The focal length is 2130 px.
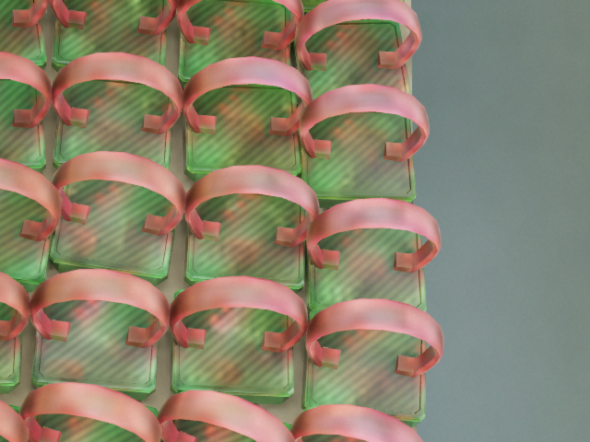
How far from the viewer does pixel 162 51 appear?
2.766 feet

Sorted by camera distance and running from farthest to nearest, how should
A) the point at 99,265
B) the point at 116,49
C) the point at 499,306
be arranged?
the point at 499,306 > the point at 116,49 > the point at 99,265

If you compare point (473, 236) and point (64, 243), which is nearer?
point (64, 243)

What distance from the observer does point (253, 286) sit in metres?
0.75

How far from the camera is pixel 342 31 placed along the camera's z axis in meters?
0.86

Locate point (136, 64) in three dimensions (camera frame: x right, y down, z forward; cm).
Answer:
(-5.9, -5.8, 79.2)

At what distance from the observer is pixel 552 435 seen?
92.8 cm

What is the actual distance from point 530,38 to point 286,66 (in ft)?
0.86

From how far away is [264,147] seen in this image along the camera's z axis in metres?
0.83

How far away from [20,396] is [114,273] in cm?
6.3

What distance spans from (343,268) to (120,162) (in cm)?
9.7

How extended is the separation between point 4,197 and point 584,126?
1.075 feet

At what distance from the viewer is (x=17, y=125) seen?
817 mm

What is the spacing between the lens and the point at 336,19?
2.681 ft

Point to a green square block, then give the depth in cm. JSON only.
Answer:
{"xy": [77, 319], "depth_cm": 77.8}

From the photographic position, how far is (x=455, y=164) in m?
0.99

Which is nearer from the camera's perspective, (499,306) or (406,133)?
(406,133)

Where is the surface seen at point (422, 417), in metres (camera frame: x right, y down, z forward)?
(0.046, 0.072, 0.776)
